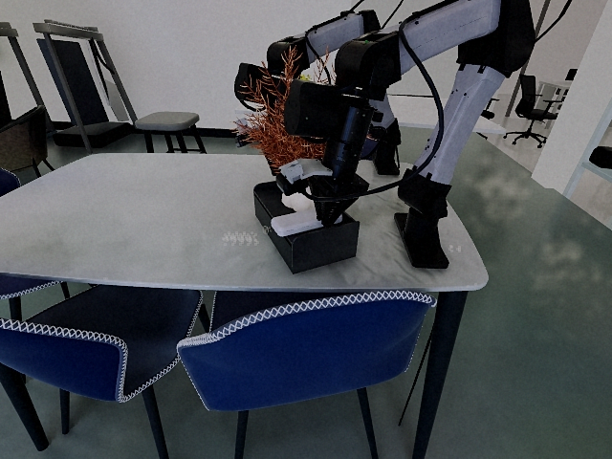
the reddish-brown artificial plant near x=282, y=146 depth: 58.5 centimeters
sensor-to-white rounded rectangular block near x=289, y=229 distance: 56.4 centimeters
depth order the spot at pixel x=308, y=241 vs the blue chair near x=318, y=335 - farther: The spot at pixel x=308, y=241
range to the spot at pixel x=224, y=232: 70.7 centimeters
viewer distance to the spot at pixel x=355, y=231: 59.8 centimeters
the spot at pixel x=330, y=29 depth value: 69.5 centimeters
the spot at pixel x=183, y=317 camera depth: 86.8 centimeters
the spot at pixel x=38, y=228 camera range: 71.4 centimeters
